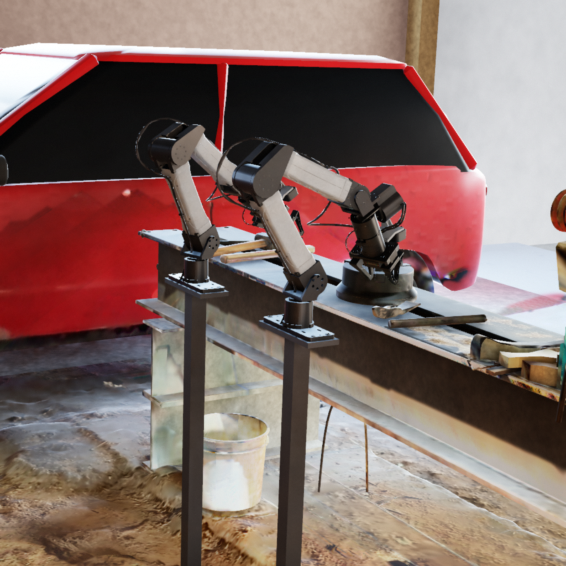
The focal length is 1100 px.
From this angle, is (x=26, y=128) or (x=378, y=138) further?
(x=378, y=138)

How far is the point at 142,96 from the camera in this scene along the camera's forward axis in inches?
171.51

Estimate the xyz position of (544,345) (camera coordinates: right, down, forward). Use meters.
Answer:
(0.550, 0.131, 2.315)

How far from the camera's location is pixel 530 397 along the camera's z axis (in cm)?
221.2

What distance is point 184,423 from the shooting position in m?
2.933

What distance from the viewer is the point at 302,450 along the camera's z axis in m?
2.487

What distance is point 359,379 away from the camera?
8.948 feet

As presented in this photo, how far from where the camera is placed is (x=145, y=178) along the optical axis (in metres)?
4.330

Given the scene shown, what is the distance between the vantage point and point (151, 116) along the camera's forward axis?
4362 millimetres

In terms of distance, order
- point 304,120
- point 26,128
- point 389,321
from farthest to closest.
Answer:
point 304,120
point 26,128
point 389,321

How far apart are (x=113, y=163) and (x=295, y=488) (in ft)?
6.944

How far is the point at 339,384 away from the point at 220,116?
1995 millimetres

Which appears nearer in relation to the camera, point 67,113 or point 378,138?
point 67,113

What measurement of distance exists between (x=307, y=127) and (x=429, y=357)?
2.416 metres

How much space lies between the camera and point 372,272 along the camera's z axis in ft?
8.552

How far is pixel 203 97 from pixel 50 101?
0.652m

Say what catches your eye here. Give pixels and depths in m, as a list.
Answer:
- pale yellow wooden block [505, 357]: 2.187 m
- pale wooden handle [231, 256]: 3.159 m
- brown block [539, 372]: 2.115 m
- long metal bar [474, 317]: 2.565 m

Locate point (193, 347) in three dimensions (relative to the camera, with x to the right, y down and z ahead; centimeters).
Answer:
(-23.3, 16.8, 286.6)
